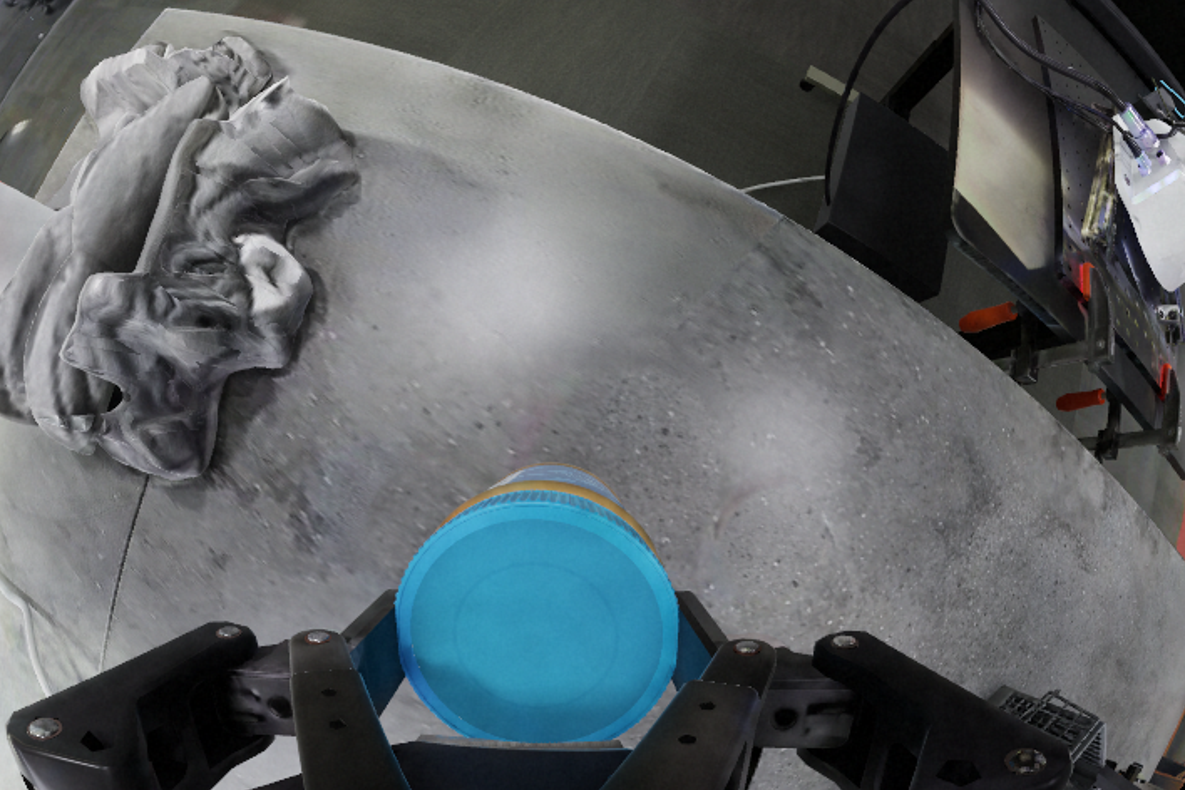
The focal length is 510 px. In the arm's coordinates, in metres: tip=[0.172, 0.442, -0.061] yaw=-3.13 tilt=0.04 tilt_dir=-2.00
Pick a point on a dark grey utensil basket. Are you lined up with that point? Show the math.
Dark grey utensil basket: pixel (1031, 710)
Going straight down, the gripper lands at: (541, 605)
Gap right in the picture ~ 0.373 m
Gap up in the picture ~ -0.179 m
Picture right, in the arm's axes = (cos(yaw), sin(yaw)) = (cos(-3.13), sin(-3.13)) = (-1.000, -0.012)
Picture up, in the arm's axes = (-sin(yaw), cos(yaw)) = (0.012, -1.000)
Move = gap right * picture right + gap up * picture up = 0.373 * (-1.000, -0.012) + (-0.179) * (0.012, -1.000) = (-0.375, 0.175) m
New position = tip + move = (0.172, 0.442) + (-0.375, 0.175) = (-0.203, 0.617) m
Distance to move = sqrt((-0.375)**2 + 0.175**2) = 0.414 m
Lined up (within 0.02 m)? 0.414 >= 0.02, so no
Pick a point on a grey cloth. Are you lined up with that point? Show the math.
Grey cloth: pixel (169, 174)
Going straight down, the gripper lands at: (541, 605)
Gap right in the picture ~ -0.240 m
Gap up in the picture ~ 0.211 m
Picture right, in the arm's axes = (cos(yaw), sin(yaw)) = (cos(-3.13), sin(-3.13)) = (-1.000, -0.012)
Picture up, in the arm's axes = (-sin(yaw), cos(yaw)) = (0.012, -1.000)
Move = gap right * picture right + gap up * picture up = -0.240 * (-1.000, -0.012) + 0.211 * (0.012, -1.000) = (0.243, -0.208) m
New position = tip + move = (0.172, 0.442) + (0.243, -0.208) = (0.415, 0.234) m
Distance to move = sqrt(0.243**2 + (-0.208)**2) = 0.320 m
Lined up (within 0.02 m)? 0.320 >= 0.02, so no
